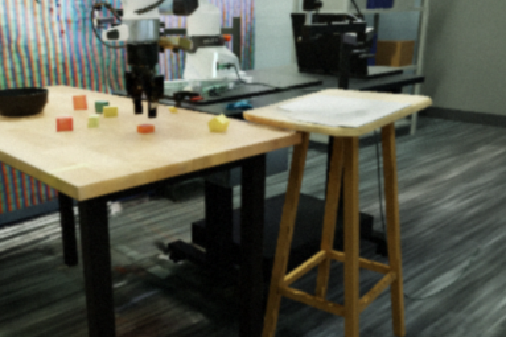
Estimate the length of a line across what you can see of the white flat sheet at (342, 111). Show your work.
True size ≈ 27.0 cm
Edges: (280, 106), (385, 116)
Apparent size = √((385 − 280)² + (116 − 106)²) = 105 px
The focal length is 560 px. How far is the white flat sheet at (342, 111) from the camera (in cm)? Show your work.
Depth = focal length × true size / apparent size = 560 × 27.0 / 105 = 144.0 cm
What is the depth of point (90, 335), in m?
1.189
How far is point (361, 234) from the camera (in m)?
2.290
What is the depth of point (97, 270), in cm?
111.8
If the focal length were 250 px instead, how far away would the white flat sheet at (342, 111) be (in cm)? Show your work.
Depth = focal length × true size / apparent size = 250 × 27.0 / 105 = 64.3 cm
